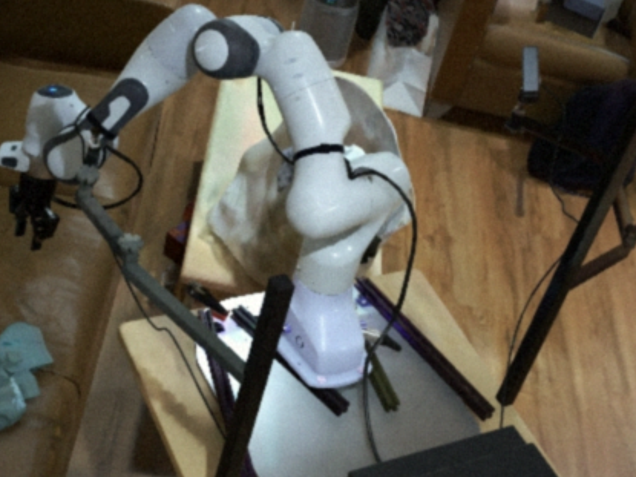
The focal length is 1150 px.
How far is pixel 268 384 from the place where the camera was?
6.994 ft

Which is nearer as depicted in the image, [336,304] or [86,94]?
[336,304]

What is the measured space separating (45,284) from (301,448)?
0.89 meters

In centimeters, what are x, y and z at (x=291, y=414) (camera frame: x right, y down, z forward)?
(-4.7, 32.0, 208.9)

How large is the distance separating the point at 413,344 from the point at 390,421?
0.678 feet

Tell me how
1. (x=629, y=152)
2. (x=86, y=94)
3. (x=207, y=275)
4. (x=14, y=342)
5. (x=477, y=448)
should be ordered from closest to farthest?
(x=629, y=152)
(x=477, y=448)
(x=14, y=342)
(x=207, y=275)
(x=86, y=94)

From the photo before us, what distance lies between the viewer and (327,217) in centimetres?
191.5

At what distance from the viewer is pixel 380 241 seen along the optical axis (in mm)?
2602

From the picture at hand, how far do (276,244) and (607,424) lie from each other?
1267 mm

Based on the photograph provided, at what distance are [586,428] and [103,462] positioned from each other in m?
1.39

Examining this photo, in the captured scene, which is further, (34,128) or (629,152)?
(34,128)

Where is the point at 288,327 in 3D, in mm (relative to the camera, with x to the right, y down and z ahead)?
(-54, 166, 2147)

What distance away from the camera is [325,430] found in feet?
6.82

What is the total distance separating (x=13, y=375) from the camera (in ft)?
7.80

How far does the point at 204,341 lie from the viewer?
1694mm

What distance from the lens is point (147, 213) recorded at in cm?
359.3

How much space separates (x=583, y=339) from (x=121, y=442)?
1.51 m

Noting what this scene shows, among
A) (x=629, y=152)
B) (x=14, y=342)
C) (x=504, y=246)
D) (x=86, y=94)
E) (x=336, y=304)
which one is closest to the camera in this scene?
(x=629, y=152)

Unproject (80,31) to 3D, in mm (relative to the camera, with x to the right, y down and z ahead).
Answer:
(-675, -588, 3281)

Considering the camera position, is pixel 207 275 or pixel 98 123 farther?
pixel 207 275

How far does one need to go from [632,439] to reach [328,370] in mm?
1554

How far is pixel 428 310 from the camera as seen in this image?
7.867ft

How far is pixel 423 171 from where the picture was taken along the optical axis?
4.09 meters
